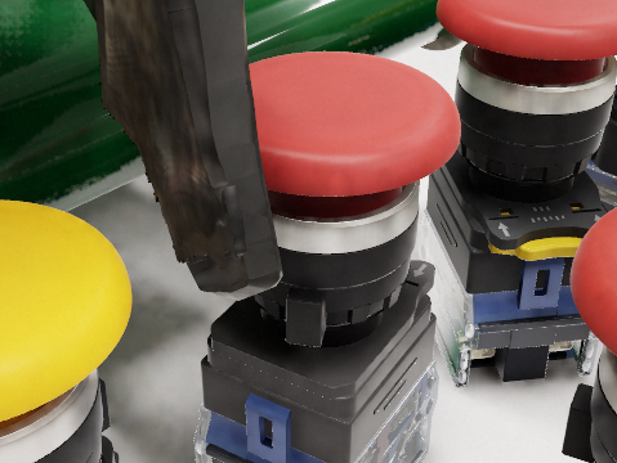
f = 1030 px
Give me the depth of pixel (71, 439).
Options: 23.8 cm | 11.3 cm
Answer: 11.3 cm
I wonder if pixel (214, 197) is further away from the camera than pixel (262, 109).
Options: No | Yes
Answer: No
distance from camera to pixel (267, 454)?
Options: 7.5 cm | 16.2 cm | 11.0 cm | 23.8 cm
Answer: 16.2 cm
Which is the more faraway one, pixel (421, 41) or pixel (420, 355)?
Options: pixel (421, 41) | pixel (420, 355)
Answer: pixel (421, 41)
